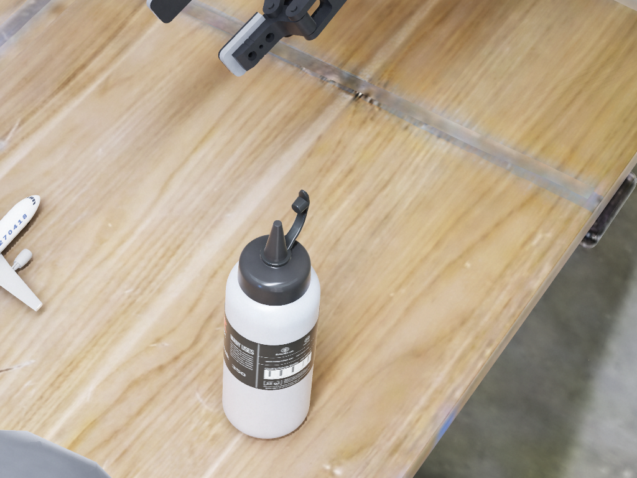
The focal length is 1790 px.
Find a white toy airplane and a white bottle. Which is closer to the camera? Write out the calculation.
White toy airplane: pixel (20, 215), depth ≈ 131.5 cm
White bottle: pixel (280, 354), depth ≈ 115.1 cm
Depths: 115.1 < 131.5
Closer to the camera: white bottle
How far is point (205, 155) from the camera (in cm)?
139.4
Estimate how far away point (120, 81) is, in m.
1.44
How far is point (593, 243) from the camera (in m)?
1.40
